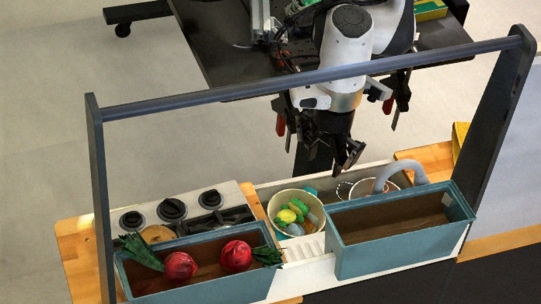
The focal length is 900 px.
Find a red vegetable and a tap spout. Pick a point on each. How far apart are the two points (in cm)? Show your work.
Red vegetable: pixel (176, 270), depth: about 146.1 cm
Tap spout: pixel (417, 169), depth: about 162.4 cm
Gap across the image: about 44.8 cm
Depth gap = 162.4 - 146.1 = 16.3 cm
Distance = sqrt(gap across the image^2 + depth gap^2) = sqrt(44.8^2 + 16.3^2) = 47.7 cm
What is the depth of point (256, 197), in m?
1.804
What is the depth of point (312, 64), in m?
1.859
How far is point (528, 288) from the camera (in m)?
1.993
